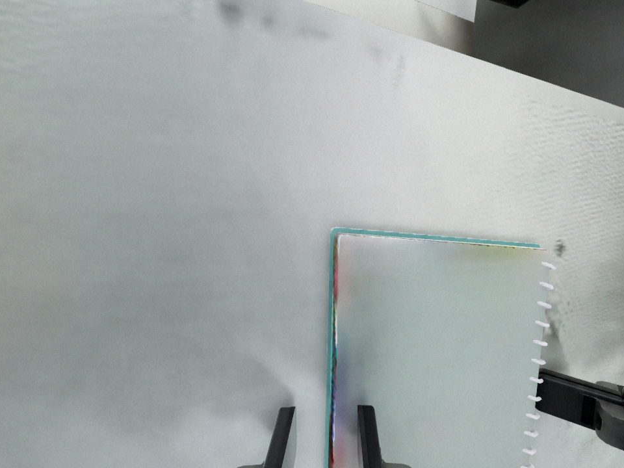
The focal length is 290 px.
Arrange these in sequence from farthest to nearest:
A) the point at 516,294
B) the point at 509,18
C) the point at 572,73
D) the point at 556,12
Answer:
the point at 509,18, the point at 556,12, the point at 572,73, the point at 516,294

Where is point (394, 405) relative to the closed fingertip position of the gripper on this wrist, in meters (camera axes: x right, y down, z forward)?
(0.032, -0.003, 0.006)

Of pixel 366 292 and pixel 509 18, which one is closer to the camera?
pixel 366 292

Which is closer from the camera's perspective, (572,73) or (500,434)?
(500,434)

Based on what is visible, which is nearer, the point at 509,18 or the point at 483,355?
the point at 483,355

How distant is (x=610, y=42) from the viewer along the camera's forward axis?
88.6 cm

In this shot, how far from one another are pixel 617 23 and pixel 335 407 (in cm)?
147.2

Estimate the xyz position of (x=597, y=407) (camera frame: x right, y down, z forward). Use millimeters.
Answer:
(152, 92, 138)

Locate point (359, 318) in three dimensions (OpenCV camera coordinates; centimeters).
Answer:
(2.2, 3.7, 12.6)

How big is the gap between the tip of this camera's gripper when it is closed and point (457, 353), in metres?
0.072

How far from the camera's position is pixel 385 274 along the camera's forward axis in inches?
4.98

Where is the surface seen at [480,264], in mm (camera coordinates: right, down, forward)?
(86, 16, 138)

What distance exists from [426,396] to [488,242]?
0.085m

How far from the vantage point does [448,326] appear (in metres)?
0.137

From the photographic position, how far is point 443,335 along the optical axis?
0.450ft

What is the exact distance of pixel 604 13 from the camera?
2.978 feet

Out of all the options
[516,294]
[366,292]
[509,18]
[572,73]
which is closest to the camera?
[366,292]

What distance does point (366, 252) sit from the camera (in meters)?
0.123

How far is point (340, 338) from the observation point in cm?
12.5

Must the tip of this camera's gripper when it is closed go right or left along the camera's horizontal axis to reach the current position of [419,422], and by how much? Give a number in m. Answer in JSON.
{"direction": "right", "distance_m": 0.046}

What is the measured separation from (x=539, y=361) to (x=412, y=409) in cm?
8.2

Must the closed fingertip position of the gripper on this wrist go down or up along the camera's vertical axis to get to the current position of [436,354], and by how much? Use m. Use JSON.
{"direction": "up", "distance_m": 0.026}

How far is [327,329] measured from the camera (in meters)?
0.131

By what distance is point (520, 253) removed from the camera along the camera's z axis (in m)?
0.143

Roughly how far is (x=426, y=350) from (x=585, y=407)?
0.107 meters

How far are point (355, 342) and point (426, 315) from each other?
3.7 cm

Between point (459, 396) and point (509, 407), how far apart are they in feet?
0.126
